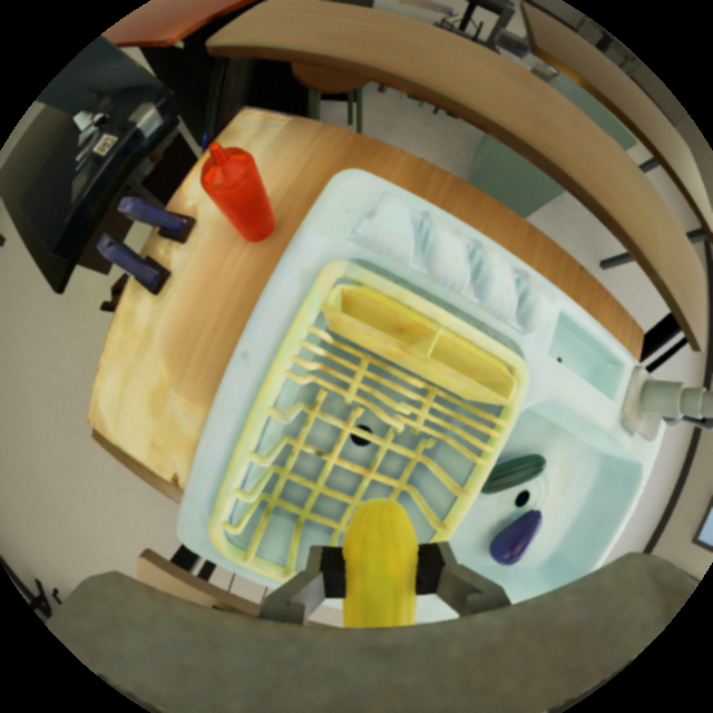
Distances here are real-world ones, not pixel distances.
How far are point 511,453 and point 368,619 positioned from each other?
18.3 centimetres

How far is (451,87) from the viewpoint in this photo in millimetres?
129

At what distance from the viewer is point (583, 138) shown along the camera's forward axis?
13.9 centimetres

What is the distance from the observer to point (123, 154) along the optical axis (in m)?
0.251

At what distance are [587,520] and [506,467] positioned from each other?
167 millimetres

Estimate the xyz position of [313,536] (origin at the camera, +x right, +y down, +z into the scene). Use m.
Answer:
(-0.032, 0.132, 0.178)

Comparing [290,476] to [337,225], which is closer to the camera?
[337,225]

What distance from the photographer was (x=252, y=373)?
13.3 centimetres

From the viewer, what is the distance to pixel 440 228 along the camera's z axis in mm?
122

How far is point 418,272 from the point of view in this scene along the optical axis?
0.454 ft

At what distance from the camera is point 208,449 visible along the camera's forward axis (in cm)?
13.1

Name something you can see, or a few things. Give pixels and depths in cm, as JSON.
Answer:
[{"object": "grey faucet spout", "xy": [666, 401], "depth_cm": 11.9}, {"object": "red squeeze bottle", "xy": [241, 179], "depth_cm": 12.9}, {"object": "purple eggplant", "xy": [508, 539], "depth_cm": 18.1}, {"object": "blue clamp", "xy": [145, 275], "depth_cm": 18.6}, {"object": "yellow dish rack", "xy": [360, 314], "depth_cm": 15.9}, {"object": "black case", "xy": [98, 178], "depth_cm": 23.9}]

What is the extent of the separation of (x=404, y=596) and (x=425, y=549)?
0.070ft

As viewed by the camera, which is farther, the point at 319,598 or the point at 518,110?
the point at 518,110

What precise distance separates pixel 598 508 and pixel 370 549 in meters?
0.295

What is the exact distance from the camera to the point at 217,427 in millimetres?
132

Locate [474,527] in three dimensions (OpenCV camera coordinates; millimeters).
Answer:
(105, 152, 205)
